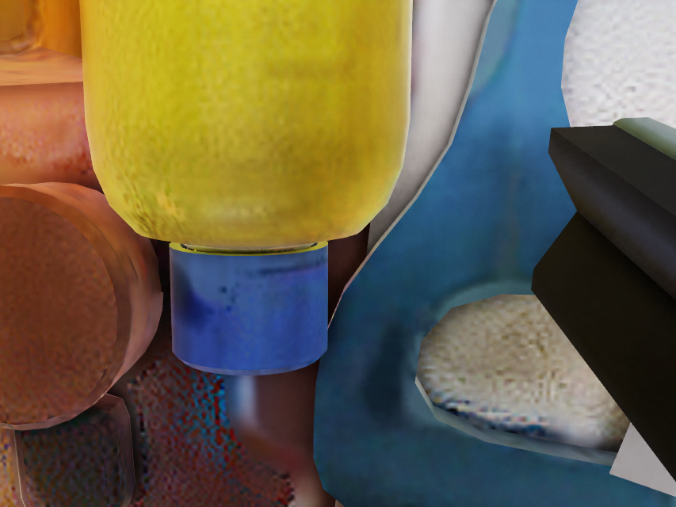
> Looking at the image, does the point at (462, 354) sit to the right of the end effector? Yes or no?
yes
> If the gripper moves 13 mm in the direction it points, is it still short of the point at (395, 74), or not? Yes or no?
yes
> If the hand keeps moving straight where it points, how far until the fingertips are level with the point at (364, 371) (millimeters)?
The point at (364, 371) is 27 mm ahead.
> After going 10 mm forward, am I still short of the point at (462, 354)? Yes or no?
yes
> Please state the horizontal and vertical adjustment that aligns the gripper's axis with the point at (395, 74). (Unit: millimeters)
Approximately 24 mm to the right and 11 mm up.
> how far left-right is the point at (364, 371) relative to the hand
(Unit: millimeters)
My estimate is 23 mm to the right.
> Give the vertical distance between the gripper's pointing direction and the point at (462, 354) in the hand-mounted camera view. (Unit: millimeters)
Nudge it 47 mm down.
